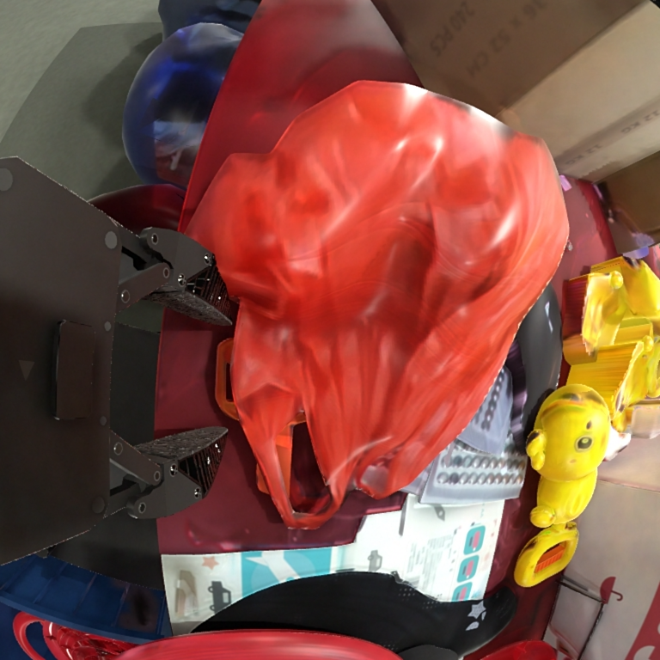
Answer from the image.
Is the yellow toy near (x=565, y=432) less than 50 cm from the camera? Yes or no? yes
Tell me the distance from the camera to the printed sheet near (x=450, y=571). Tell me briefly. The printed sheet near (x=450, y=571) sits about 23.3 cm away.
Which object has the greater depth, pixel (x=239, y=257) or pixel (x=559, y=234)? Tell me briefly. Pixel (x=559, y=234), by depth.
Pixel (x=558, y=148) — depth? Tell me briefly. The depth is 28.9 cm.
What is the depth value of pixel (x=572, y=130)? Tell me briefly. Looks like 24.6 cm.
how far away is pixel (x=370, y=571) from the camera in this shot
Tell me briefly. 21.0 cm from the camera.
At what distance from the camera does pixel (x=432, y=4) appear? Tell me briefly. It's roughly 22.9 cm from the lens.
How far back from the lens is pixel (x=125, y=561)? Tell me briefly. Somewhere near 49.1 cm.
